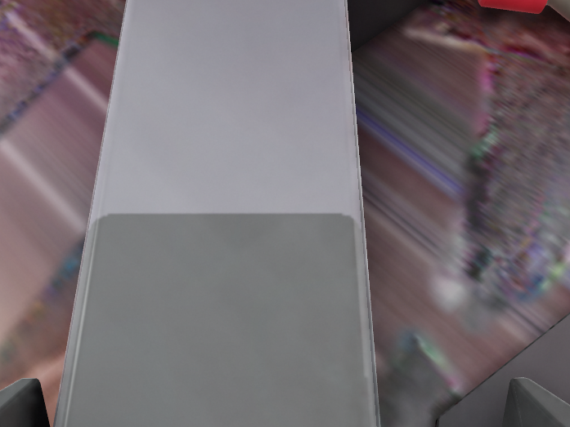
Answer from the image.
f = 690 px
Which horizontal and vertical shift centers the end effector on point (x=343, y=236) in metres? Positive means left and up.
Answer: (-0.012, 0.025)
